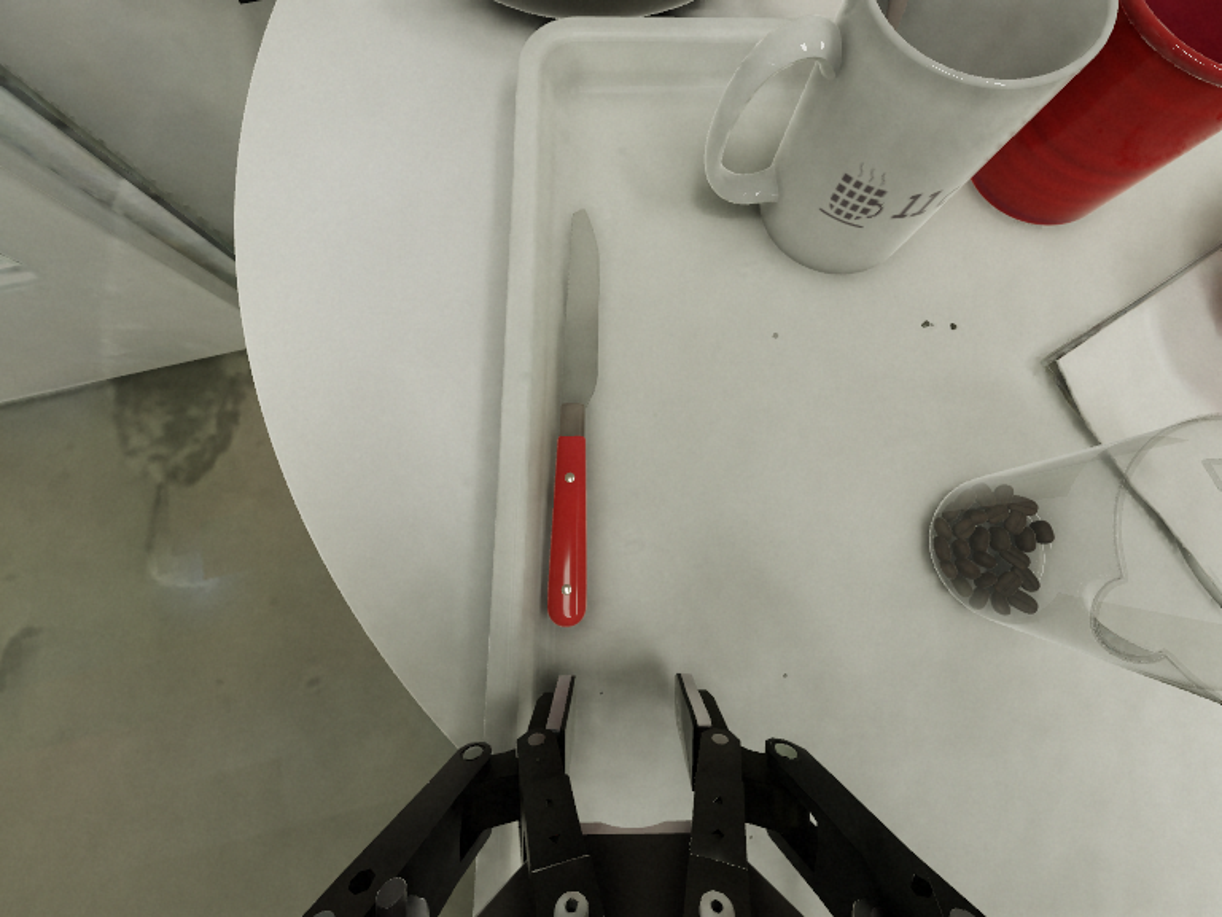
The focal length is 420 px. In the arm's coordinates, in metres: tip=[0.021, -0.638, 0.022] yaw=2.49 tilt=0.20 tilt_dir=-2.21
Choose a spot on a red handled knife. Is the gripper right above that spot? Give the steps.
Red handled knife: at (573, 411)
Going straight down, the gripper lands at: (624, 679)
Offset right in the image ≈ -0.025 m
Offset up in the image ≈ 0.123 m
Image right, in the arm's axes = (cos(yaw), sin(yaw)) = (cos(2.49), sin(2.49)) = (-0.795, 0.606)
Image up, in the arm's axes = (-sin(yaw), cos(yaw)) = (-0.606, -0.795)
Move = offset right × image right + offset up × image up = -0.025 × (-0.795, 0.606) + 0.123 × (-0.606, -0.795) = (-0.055, -0.113) m
Target = tip + move = (0.021, -0.638) + (-0.055, -0.113) = (-0.034, -0.751) m
Length of the move = √((-0.055)² + (-0.113)²) = 0.126 m
Lined up (within 0.02 m)? 0.126 ≥ 0.02, so no
